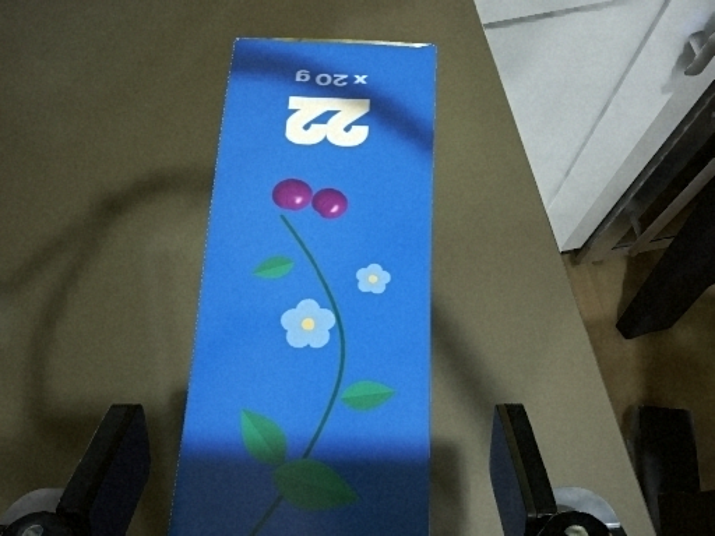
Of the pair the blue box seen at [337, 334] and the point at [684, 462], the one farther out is the point at [684, 462].
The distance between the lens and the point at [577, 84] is 63.7 cm.
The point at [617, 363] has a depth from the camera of 123.7 cm.
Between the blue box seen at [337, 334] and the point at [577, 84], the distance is 56.0 cm.
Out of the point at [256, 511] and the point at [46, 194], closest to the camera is the point at [256, 511].
